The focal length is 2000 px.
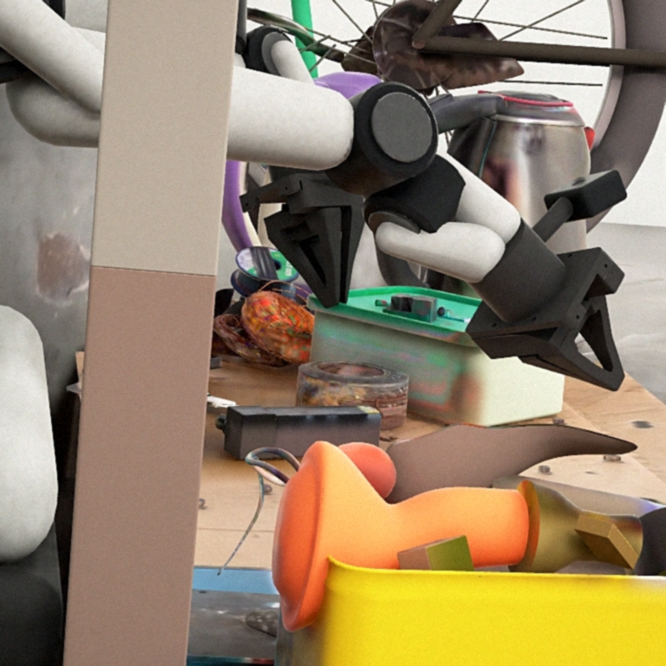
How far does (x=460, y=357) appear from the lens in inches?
60.10

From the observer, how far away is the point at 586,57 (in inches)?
82.90

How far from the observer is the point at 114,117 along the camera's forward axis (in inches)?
28.54

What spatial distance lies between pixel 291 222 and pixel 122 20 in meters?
0.875

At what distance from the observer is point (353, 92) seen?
197.4cm

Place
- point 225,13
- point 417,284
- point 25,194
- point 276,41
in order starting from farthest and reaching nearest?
point 417,284 > point 25,194 > point 276,41 > point 225,13

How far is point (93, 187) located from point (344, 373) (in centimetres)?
34.0

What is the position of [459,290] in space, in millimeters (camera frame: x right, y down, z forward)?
(119, -40, 1892)

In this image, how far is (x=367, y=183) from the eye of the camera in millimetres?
1302

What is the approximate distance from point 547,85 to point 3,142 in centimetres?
144.3

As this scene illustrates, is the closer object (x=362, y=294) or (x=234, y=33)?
(x=234, y=33)

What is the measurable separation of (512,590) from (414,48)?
1328 millimetres

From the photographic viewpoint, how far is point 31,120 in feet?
3.870

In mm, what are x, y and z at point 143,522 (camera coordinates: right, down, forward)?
(-71, 71, 752)

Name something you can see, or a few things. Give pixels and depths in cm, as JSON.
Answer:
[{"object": "orange copper wire coil", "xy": [279, 328], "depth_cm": 167.4}, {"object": "bicycle wheel", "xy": [396, 41], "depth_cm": 211.8}]

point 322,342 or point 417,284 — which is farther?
point 417,284

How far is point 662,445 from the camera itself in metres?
1.529

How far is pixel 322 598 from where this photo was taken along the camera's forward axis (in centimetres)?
83.9
